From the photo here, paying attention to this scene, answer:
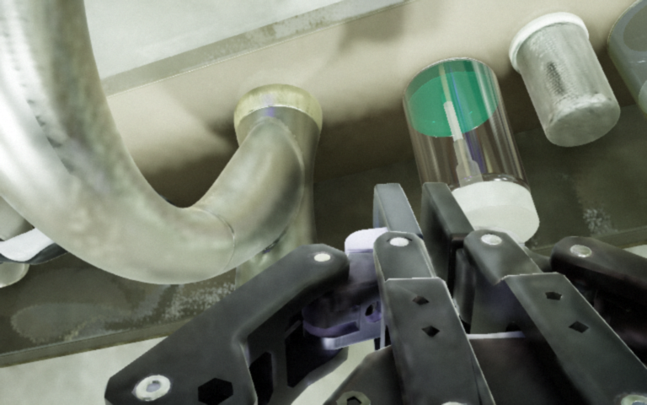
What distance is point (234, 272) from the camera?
43.6 cm

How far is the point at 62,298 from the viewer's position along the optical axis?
18.93 inches

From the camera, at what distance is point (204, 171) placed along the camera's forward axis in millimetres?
436

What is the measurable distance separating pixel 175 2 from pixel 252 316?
14.73 inches

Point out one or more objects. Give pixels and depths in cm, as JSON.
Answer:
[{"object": "steel air gap cover", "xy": [557, 48], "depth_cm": 31.7}, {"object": "soap dispenser", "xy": [455, 133], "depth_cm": 31.8}]

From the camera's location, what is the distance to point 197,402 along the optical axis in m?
0.082

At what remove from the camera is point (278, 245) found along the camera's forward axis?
0.301 metres

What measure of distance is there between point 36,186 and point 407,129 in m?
0.305

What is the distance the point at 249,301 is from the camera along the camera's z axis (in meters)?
0.105

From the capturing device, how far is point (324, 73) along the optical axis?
1.174ft

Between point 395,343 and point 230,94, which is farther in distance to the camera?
point 230,94

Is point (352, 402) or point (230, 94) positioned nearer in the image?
point (352, 402)

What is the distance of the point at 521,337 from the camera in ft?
0.327

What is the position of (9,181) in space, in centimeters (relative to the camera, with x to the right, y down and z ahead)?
(-7.9, -0.5, 13.8)

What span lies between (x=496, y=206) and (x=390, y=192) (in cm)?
14.7

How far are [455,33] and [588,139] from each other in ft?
0.331

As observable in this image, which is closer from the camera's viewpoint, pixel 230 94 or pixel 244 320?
pixel 244 320

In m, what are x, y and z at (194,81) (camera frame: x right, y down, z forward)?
(-0.084, -0.079, 0.356)
